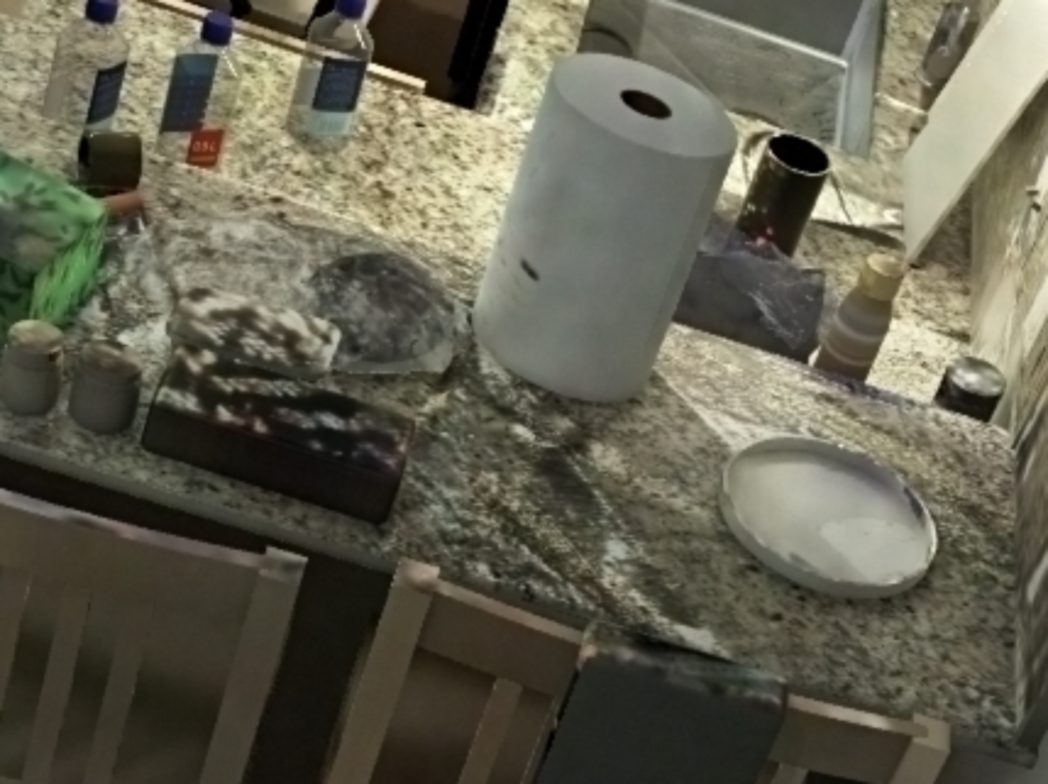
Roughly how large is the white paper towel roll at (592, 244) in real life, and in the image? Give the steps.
Real size ≈ 31.2 cm
Edge pixels: (540, 385), (659, 68)
Size in the image = √((659 − 540)² + (385 − 68)²) = 339 px
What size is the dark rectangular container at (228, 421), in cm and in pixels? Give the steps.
Real size ≈ 21.7 cm
Edge pixels: (154, 393), (402, 474)
Size in the image = √((402 − 154)² + (474 − 393)²) = 261 px
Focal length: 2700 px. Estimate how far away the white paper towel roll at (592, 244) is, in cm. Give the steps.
Depth = focal length × real size / size in the image = 2700 × 31.2 / 339 = 248.5 cm
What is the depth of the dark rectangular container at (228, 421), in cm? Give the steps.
Depth = focal length × real size / size in the image = 2700 × 21.7 / 261 = 224.5 cm
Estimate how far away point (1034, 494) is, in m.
2.575
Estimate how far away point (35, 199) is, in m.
2.347
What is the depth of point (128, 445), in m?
2.284
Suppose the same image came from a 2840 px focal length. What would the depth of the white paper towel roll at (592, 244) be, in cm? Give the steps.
Depth = focal length × real size / size in the image = 2840 × 31.2 / 339 = 261.4 cm
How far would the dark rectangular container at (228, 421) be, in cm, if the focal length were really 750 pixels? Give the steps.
Depth = focal length × real size / size in the image = 750 × 21.7 / 261 = 62.4 cm
